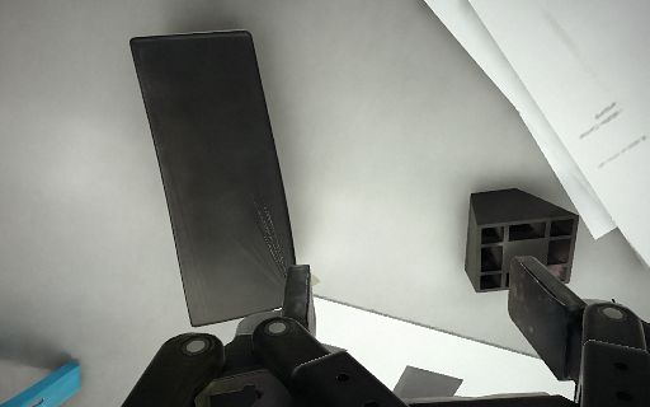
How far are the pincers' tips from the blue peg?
Roughly 241 mm.
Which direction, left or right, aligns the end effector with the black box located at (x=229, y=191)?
Left.
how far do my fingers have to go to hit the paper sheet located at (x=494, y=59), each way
Right by 54 mm; up by 74 mm; forward by 83 mm.
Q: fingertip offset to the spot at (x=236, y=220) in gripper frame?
Left by 65 mm; up by 6 mm; forward by 49 mm.
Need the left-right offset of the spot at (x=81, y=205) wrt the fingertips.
Left by 155 mm.
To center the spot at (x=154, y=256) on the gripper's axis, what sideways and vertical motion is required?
Left by 121 mm; down by 32 mm.
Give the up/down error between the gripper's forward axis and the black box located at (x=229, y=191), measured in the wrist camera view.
Up by 19 mm.
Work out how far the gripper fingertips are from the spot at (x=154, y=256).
Roughly 163 mm.
